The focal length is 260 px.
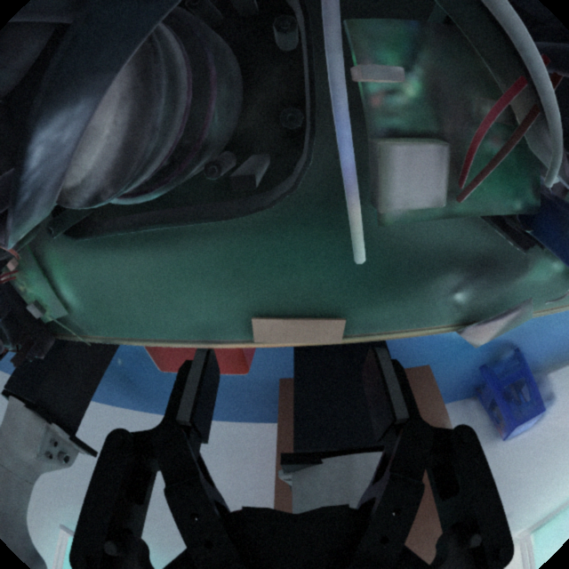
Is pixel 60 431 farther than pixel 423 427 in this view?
Yes

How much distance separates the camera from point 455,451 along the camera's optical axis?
0.207ft

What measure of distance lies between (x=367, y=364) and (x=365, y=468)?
0.674 ft

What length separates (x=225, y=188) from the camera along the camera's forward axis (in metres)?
0.091

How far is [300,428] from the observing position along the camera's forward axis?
0.900ft

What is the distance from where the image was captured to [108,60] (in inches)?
0.90

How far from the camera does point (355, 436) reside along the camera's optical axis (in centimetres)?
25.7

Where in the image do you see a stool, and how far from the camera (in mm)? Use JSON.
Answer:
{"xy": [524, 418], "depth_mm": 957}

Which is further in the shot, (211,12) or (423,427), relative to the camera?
(423,427)

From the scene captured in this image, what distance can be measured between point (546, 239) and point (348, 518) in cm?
11.3

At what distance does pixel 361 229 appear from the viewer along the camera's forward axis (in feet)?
0.116

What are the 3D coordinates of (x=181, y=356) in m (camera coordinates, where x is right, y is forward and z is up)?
(-0.258, 0.610, -0.182)

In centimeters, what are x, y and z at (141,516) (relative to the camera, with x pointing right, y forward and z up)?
(-5.2, 5.9, -8.5)

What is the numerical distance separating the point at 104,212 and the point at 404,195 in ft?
0.383

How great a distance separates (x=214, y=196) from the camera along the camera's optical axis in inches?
3.65

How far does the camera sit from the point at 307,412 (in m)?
0.291

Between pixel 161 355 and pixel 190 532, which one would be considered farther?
pixel 161 355

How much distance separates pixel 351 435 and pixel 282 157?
289 mm

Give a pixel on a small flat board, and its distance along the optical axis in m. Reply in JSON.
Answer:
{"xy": [291, 330], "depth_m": 0.130}
